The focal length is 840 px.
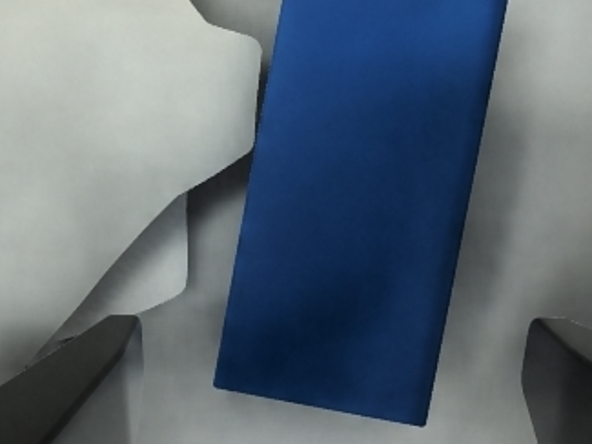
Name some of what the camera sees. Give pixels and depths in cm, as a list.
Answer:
- blue block (332, 304): 11.5 cm

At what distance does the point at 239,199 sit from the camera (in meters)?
0.144

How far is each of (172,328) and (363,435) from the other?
0.038 m

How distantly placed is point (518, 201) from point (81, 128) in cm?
7.5

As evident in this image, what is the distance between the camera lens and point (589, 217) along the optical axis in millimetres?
148

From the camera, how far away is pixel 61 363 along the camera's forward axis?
0.289 ft

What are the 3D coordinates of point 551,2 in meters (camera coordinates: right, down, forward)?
(0.043, -0.037, 0.147)

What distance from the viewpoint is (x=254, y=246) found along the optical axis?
0.114 meters

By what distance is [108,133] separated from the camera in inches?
4.69

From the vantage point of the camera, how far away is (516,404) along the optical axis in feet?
0.483

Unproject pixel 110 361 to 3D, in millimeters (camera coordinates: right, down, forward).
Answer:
(-20, 15, 89)

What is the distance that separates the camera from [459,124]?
11.6 centimetres

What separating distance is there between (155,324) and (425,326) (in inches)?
1.98

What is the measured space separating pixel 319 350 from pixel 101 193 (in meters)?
0.039

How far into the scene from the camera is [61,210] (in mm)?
119
